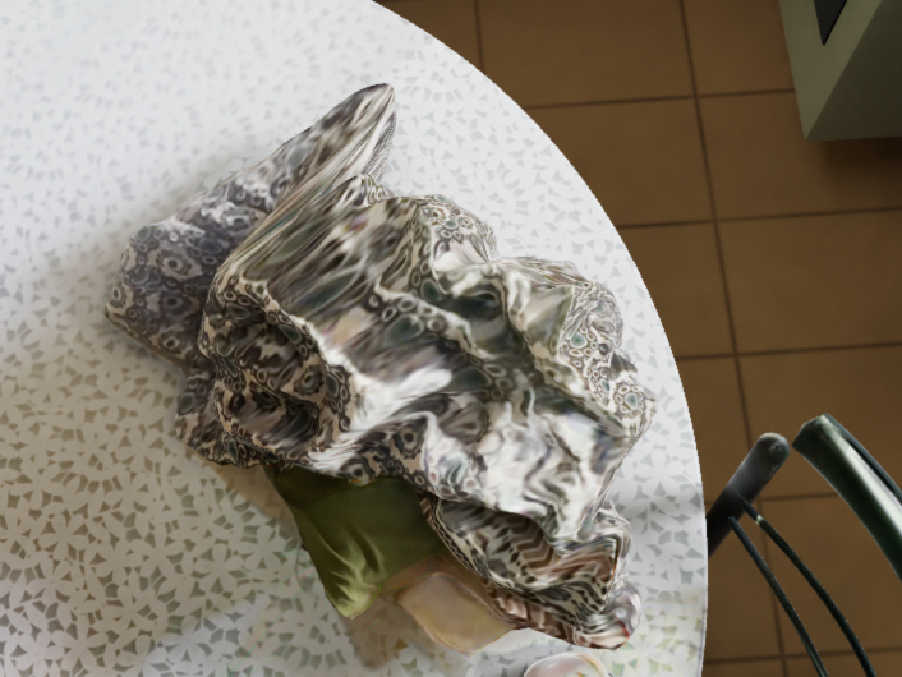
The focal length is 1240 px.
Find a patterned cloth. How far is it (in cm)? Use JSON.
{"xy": [275, 342], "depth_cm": 72.1}
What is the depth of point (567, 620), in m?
0.739
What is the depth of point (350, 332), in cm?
68.4
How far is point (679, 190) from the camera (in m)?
1.777
